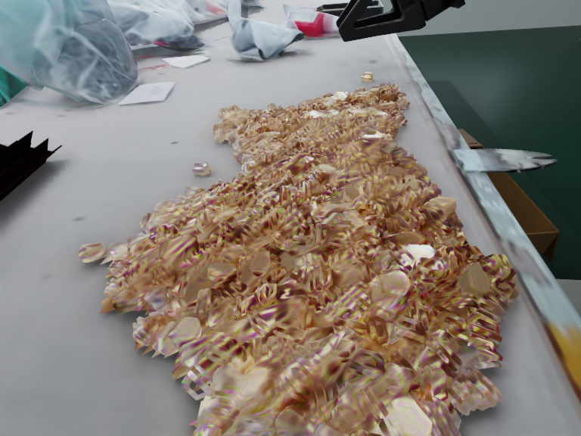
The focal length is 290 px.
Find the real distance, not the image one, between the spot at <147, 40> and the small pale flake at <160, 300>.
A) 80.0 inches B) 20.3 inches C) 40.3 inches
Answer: B
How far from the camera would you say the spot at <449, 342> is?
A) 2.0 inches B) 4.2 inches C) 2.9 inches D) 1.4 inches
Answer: B
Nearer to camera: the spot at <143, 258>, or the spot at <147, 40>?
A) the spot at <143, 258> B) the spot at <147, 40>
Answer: A
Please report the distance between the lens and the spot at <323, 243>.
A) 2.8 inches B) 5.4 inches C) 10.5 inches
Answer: B
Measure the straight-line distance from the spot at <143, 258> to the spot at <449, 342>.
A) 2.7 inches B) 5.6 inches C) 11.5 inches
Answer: B
